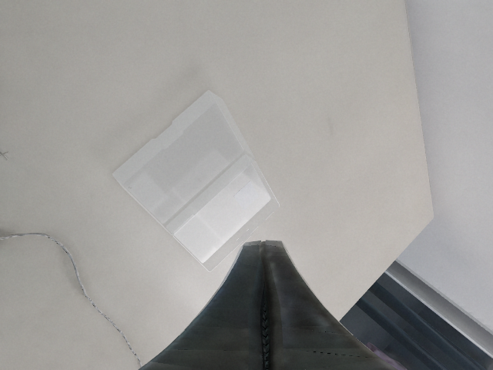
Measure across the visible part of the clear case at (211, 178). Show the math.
Actual span ≈ 11.3 cm
Edge pixels: (159, 224), (248, 146)
Span in pixels = √((248 - 159)² + (224 - 146)²) = 118 px
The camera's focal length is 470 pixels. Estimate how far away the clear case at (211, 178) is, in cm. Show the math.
Distance = focal length · actual span / span in pixels = 470 · 11.3 / 118 = 45.0 cm
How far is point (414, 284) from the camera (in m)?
1.340
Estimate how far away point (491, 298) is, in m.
1.016
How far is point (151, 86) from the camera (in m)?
0.358
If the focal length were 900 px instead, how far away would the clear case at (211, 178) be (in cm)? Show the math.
Distance = focal length · actual span / span in pixels = 900 · 11.3 / 118 = 86.2 cm
